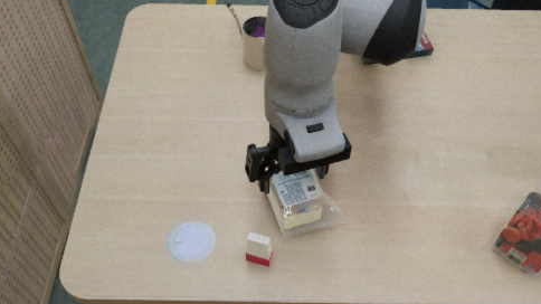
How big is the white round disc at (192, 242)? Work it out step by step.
Physical size ≈ 7.7 cm
Edges: (166, 242), (215, 242)
Size in pixels = 215 - 166 = 49 px
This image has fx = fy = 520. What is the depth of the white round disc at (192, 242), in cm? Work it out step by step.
Distance from the camera = focal length × physical size / size in pixels = 520 × 7.7 / 49 = 81.7 cm
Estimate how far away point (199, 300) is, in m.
0.773
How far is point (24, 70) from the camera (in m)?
1.347
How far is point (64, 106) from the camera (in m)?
1.601
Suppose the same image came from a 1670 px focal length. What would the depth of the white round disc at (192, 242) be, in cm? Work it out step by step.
Distance from the camera = focal length × physical size / size in pixels = 1670 × 7.7 / 49 = 262.4 cm
